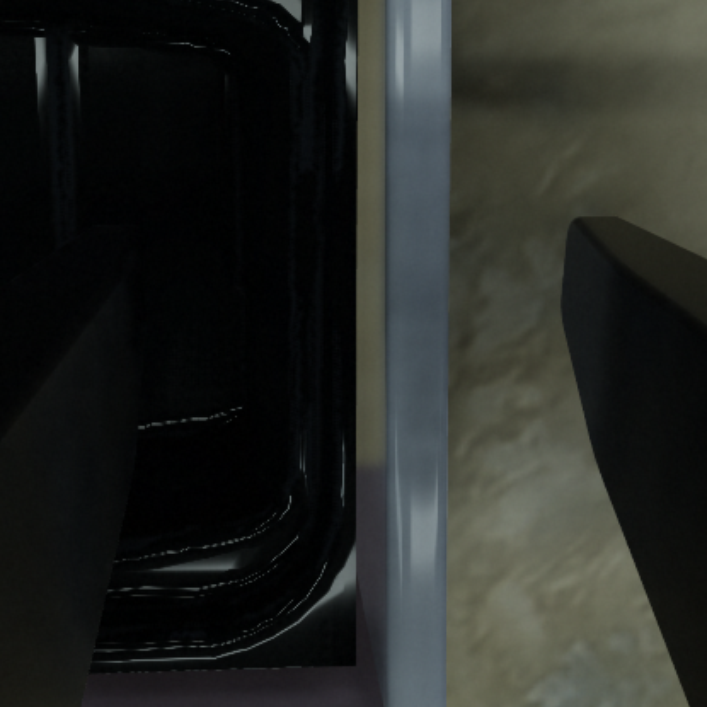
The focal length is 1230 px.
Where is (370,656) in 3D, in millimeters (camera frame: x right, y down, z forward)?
(2, 30, 131)

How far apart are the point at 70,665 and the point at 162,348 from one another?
5.2 cm

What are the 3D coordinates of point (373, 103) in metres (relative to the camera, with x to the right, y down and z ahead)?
(0.002, -0.026, 0.128)

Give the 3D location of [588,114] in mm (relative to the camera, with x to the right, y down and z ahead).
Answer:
(32, -32, 165)

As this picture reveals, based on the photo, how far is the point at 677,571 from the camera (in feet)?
0.301

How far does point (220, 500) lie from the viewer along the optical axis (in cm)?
12.8

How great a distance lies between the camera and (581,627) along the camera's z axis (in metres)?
0.187

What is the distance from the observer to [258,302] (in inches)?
5.08

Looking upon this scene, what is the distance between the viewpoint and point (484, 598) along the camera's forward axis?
0.606 feet

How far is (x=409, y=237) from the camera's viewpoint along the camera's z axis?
108mm

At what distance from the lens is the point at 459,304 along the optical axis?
6.76 inches

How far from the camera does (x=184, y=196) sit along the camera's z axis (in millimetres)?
130

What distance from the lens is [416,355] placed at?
0.364 feet
